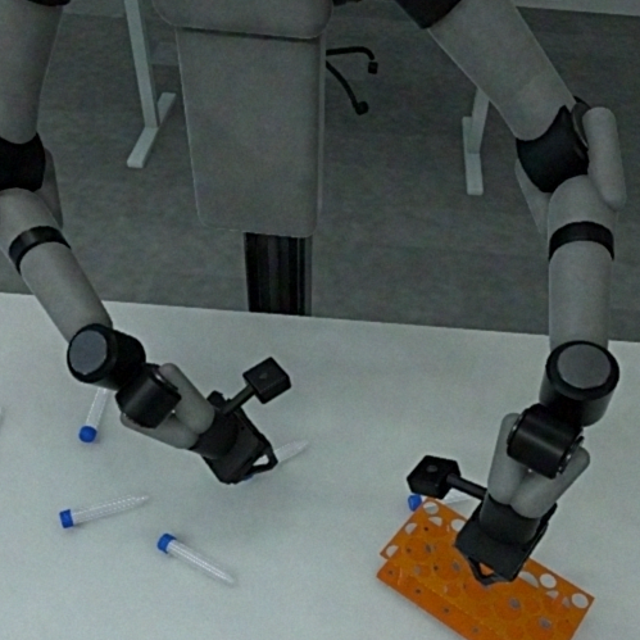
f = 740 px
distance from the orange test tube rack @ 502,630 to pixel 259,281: 736 mm
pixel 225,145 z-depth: 978 mm
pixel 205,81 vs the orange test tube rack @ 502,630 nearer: The orange test tube rack @ 502,630
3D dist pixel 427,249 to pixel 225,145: 1697 mm
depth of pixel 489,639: 763 mm
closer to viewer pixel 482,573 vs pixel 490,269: Pixel 482,573
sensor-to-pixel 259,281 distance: 1281 mm
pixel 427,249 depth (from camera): 2600 mm
